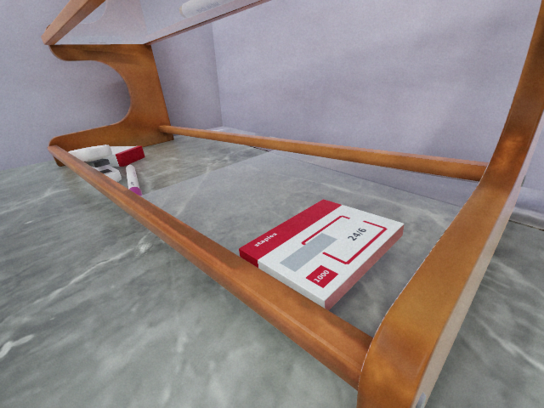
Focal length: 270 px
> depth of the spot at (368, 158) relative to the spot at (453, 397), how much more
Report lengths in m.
The spot at (368, 158) sits 0.129 m further back.
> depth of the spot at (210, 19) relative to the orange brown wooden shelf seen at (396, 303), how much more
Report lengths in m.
The spot at (210, 19) sits 0.228 m further back.
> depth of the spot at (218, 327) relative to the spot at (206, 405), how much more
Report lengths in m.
The spot at (218, 327) sits 0.027 m further back.
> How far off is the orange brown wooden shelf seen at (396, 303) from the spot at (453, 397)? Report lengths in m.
That's roughly 0.048 m.
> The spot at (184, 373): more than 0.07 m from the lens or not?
yep
